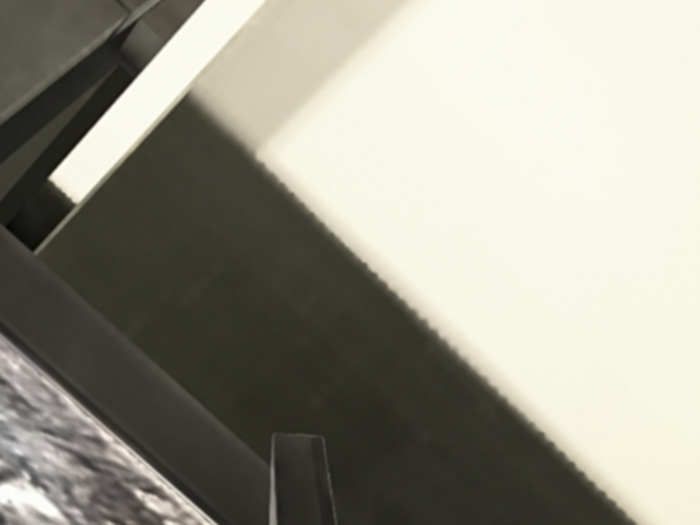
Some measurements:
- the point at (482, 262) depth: 49.8 cm
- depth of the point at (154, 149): 50.7 cm
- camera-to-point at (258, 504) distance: 36.1 cm
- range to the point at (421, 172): 48.7 cm
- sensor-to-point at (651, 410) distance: 51.2 cm
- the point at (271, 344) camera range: 53.7 cm
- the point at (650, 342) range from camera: 49.8 cm
